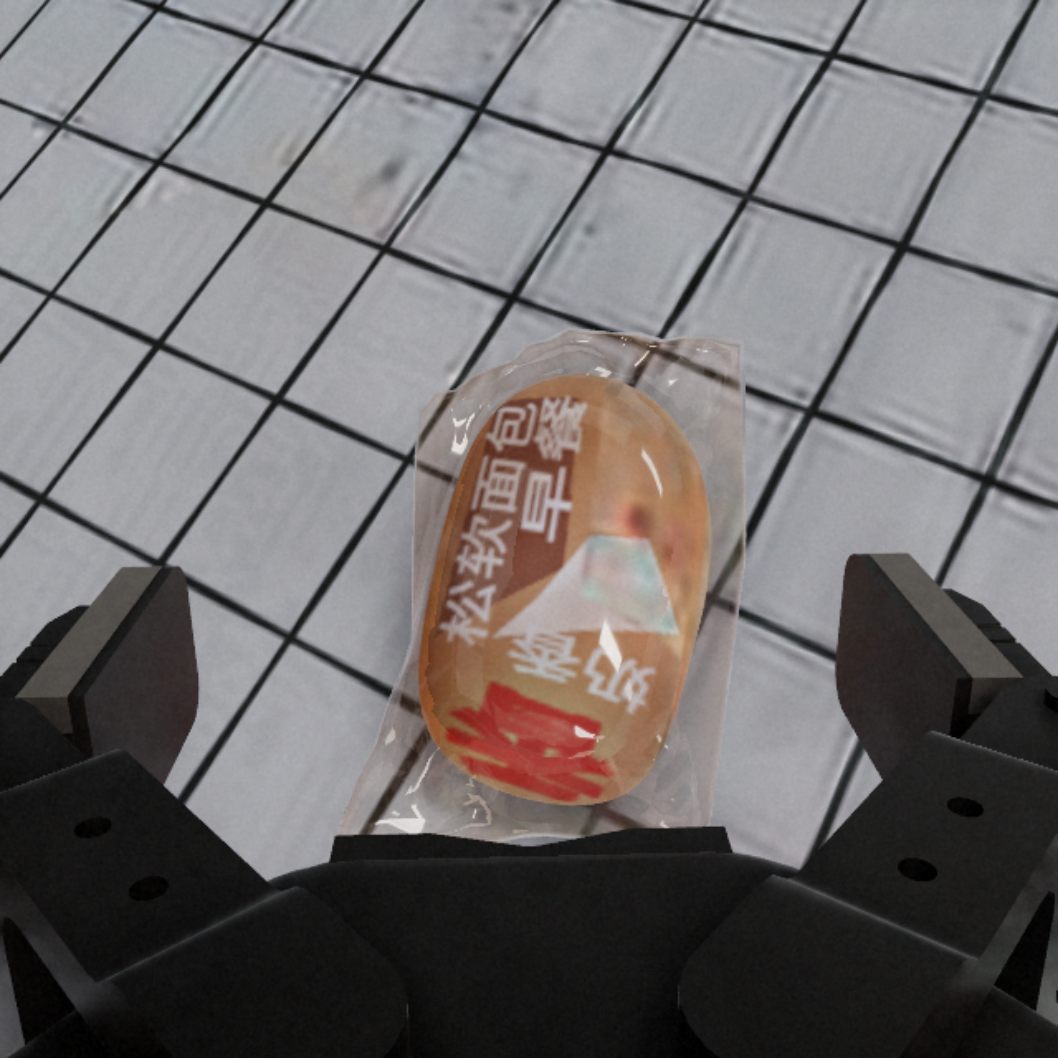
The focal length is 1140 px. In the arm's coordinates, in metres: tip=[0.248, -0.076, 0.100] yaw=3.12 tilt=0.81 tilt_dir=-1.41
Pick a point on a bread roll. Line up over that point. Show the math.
Bread roll: at (544, 696)
Going straight down, the gripper lands at: (560, 689)
Error right in the picture ≈ -0.003 m
Error up in the picture ≈ 0.000 m
Picture right, in the arm's axes = (cos(yaw), sin(yaw)) = (cos(3.12), sin(3.12)) = (-1.000, 0.022)
Picture up, in the arm's axes = (-sin(yaw), cos(yaw)) = (-0.022, -1.000)
Move = error right · picture right + error up · picture up = -0.003 · (-1.000, 0.022) + 0.000 · (-0.022, -1.000) = (0.003, 0.000) m
Target = tip + move = (0.248, -0.076) + (0.003, 0.000) = (0.251, -0.076) m
Length of the move = √(0.003² + 0.000²) = 0.003 m
Lined up already (within 0.02 m)? 0.003 < 0.02, so yes
